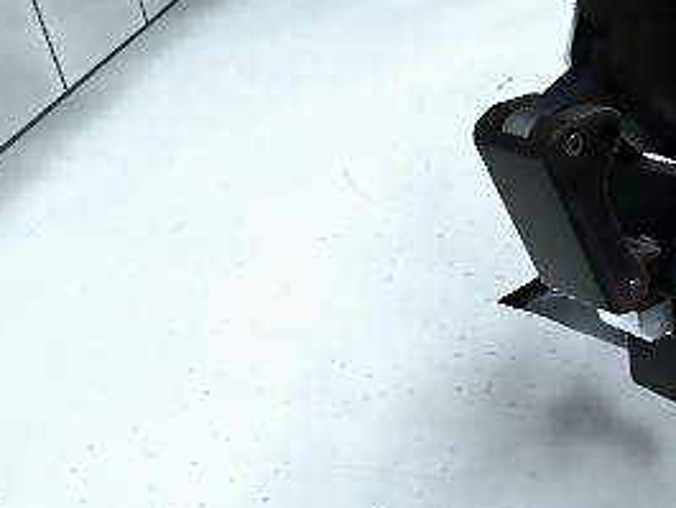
**Camera-wise, the point at (x=360, y=146) or the point at (x=585, y=220), which is closer?**
the point at (x=585, y=220)

**How far does the point at (x=442, y=195) lie from the point of view of this shot?**
0.582 m

**Work out how far the point at (x=238, y=11) is from the camera's viewpoint.**
1.093 m

**How far off is the point at (x=593, y=49) from whoever took this picture?**
0.265 m

